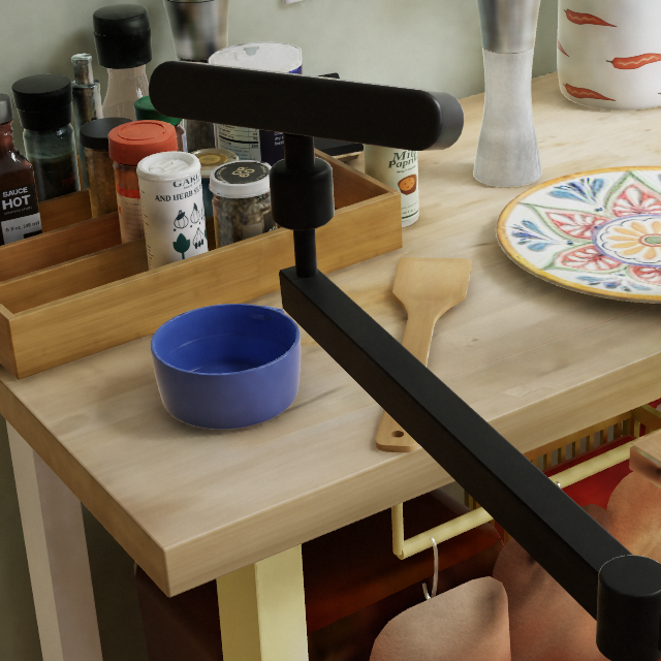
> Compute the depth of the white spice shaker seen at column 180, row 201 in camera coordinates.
~1.24 m
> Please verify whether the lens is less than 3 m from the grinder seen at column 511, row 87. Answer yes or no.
Yes
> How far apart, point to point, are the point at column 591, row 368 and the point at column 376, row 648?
~0.26 m
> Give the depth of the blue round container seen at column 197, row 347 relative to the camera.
~1.19 m
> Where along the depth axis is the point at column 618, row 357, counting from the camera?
~1.19 m
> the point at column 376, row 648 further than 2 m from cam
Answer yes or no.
No
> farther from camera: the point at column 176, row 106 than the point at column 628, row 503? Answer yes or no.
No
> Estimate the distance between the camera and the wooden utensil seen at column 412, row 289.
~1.29 m
